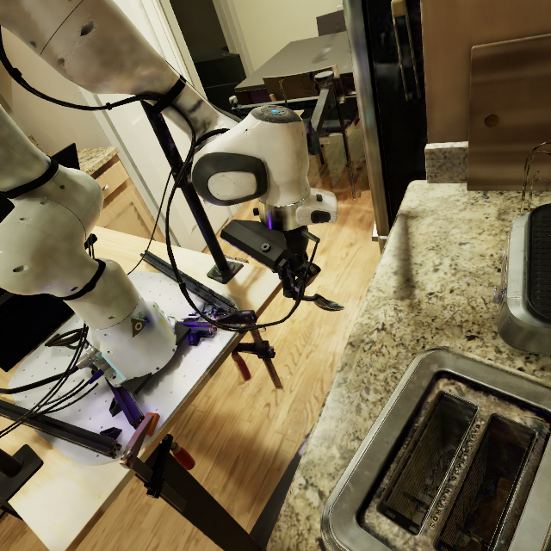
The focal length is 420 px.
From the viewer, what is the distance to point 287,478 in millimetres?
1474

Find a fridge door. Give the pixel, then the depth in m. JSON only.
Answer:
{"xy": [372, 127], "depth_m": 1.083}

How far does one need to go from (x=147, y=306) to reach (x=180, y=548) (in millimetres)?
1116

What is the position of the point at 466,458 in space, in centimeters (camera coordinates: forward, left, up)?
(40.4, -18.5, -17.8)

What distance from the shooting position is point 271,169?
60.0 cm

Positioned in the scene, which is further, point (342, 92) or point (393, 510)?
point (342, 92)

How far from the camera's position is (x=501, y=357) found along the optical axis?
67.2 centimetres

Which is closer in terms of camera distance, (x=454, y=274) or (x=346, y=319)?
(x=454, y=274)

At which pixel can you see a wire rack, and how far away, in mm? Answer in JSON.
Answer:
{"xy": [522, 207], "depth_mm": 883}

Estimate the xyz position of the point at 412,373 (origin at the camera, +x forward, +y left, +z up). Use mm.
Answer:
(474, -156, -111)

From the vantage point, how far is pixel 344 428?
66.0cm

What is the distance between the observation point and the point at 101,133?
2060mm

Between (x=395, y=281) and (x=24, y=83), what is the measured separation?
70.3 cm

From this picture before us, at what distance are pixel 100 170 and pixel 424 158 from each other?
1592 millimetres

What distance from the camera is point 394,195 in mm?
1195

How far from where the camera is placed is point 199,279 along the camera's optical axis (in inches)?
42.38

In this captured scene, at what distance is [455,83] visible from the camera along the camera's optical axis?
35.86 inches

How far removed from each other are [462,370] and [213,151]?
1.389 feet

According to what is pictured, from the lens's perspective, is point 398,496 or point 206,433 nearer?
point 398,496
